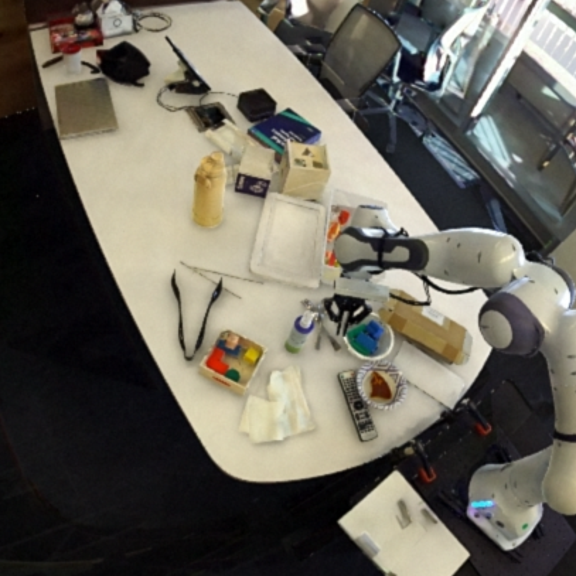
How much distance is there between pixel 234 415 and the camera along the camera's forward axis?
117.8 centimetres

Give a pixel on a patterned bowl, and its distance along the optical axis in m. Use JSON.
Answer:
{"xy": [389, 375], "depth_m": 1.318}

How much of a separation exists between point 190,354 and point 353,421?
47.2 cm

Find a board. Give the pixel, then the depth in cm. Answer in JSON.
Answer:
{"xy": [405, 528], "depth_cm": 94.1}

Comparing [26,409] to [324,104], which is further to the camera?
[324,104]

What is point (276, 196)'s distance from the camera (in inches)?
62.31

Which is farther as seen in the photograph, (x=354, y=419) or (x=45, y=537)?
(x=45, y=537)

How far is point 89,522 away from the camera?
155.2 centimetres

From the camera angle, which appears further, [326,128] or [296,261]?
[326,128]

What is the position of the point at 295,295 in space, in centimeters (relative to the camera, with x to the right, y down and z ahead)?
(2.1, 2.1, 140.9)

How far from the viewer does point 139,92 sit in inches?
69.17

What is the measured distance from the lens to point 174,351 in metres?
1.234

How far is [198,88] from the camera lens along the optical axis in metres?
1.814

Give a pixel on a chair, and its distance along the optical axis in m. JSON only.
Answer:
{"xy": [409, 50], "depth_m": 2.430}

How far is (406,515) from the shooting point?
953 mm

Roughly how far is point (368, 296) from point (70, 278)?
1569 millimetres

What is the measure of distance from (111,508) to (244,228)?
1188 millimetres

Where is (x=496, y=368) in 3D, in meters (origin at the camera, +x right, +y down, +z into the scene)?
(1.099, 0.439, 2.306)

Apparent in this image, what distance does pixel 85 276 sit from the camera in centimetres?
209.6

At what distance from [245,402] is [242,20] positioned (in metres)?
2.030
